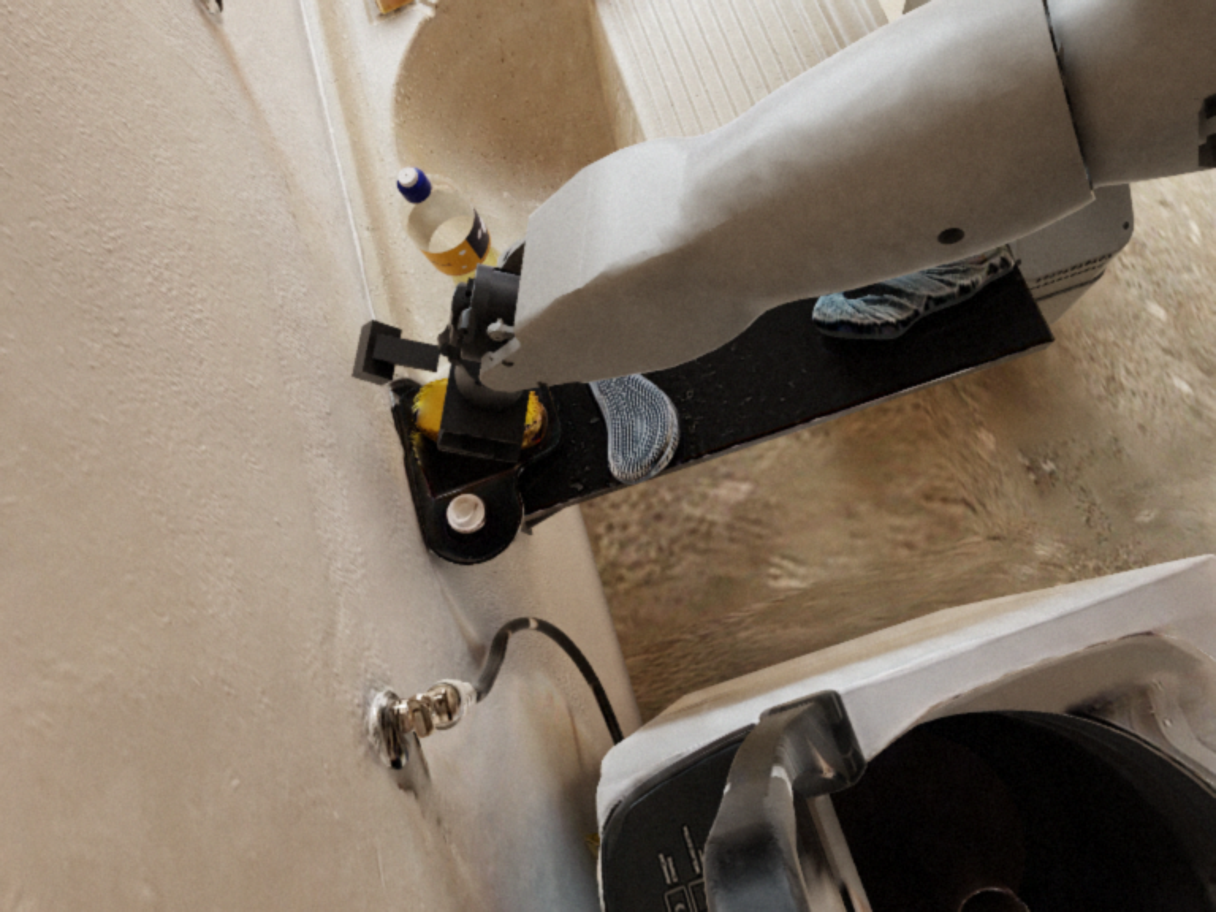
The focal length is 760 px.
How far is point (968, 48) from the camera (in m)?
0.280
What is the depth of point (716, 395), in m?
0.716
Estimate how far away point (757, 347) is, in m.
0.721
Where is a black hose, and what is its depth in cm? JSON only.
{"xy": [494, 656], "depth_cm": 71.0}
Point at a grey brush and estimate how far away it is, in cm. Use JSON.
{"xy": [635, 412], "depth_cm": 69.3}
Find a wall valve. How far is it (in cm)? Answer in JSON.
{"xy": [404, 713], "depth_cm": 50.3}
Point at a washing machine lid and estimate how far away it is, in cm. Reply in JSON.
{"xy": [759, 824], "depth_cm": 27.7}
